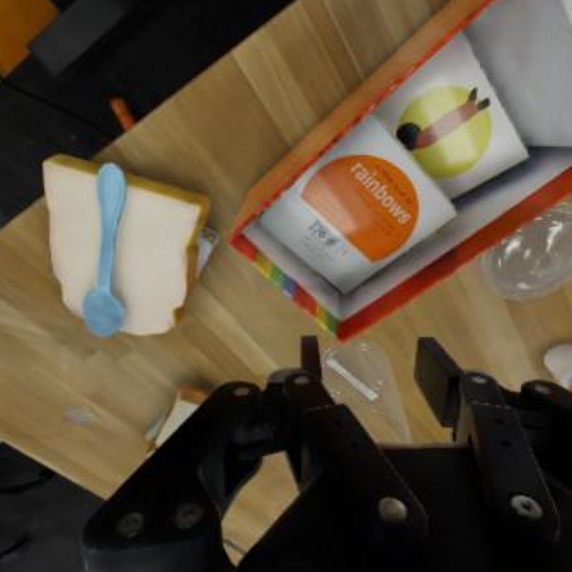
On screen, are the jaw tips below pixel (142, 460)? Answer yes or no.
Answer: No.
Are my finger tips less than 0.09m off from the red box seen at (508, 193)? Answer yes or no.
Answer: No
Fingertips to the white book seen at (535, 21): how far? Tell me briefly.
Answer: Measured from the fingertips, the white book seen at (535, 21) is 0.171m away.
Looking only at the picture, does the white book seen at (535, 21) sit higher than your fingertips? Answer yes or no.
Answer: Yes.
